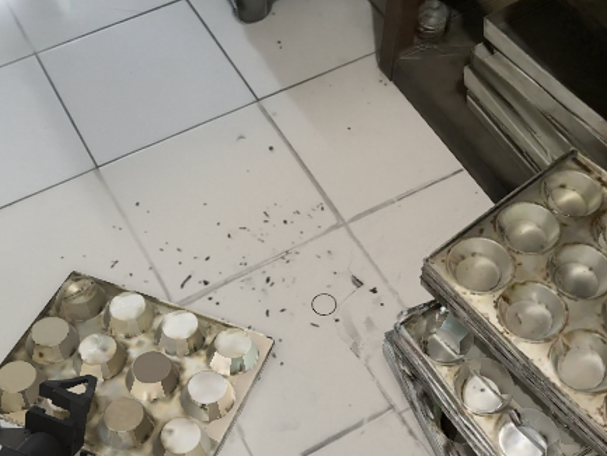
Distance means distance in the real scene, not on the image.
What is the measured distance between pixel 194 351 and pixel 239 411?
117mm

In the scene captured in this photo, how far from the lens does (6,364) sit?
4.214 ft

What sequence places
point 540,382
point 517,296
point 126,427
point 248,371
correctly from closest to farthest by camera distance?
1. point 540,382
2. point 517,296
3. point 126,427
4. point 248,371

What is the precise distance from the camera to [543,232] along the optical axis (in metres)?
1.156

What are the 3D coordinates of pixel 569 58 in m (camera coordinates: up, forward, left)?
(0.243, 1.321, -0.382)

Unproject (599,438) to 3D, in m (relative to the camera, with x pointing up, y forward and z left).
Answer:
(-0.228, 0.992, -0.320)

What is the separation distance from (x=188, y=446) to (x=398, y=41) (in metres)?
0.765

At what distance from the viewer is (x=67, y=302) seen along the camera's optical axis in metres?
1.333

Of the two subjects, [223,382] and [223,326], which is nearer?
[223,382]

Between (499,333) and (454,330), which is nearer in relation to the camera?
(499,333)

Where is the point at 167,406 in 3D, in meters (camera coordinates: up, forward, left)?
(-0.241, 1.248, 0.184)

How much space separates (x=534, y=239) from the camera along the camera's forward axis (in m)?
1.151

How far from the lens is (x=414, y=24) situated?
1.535 metres

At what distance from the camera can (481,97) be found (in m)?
1.412

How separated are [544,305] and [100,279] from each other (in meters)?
0.668

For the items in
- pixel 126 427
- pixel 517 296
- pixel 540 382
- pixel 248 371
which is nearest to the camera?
pixel 540 382

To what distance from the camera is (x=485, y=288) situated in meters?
1.112

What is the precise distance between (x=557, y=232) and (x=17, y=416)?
740 mm

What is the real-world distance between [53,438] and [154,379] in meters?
0.179

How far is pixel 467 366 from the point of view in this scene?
112.2 cm

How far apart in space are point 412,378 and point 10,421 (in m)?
0.539

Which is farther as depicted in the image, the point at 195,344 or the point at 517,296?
the point at 195,344

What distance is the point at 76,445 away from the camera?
1112 mm
